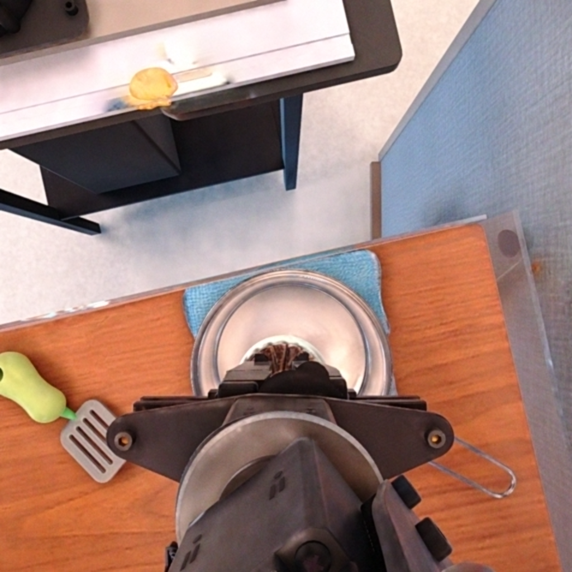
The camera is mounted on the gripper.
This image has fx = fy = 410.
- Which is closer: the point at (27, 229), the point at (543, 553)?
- the point at (543, 553)
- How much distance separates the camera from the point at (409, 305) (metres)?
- Looks like 0.237 m.
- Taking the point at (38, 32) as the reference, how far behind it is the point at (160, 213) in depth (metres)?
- Around 0.739 m, I think.
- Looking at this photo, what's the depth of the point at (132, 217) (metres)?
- Roughly 0.960 m from the viewpoint.
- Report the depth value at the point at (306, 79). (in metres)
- The camera is 0.245 m from the point at (306, 79).
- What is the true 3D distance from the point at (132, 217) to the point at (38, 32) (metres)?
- It comes to 0.773 m.
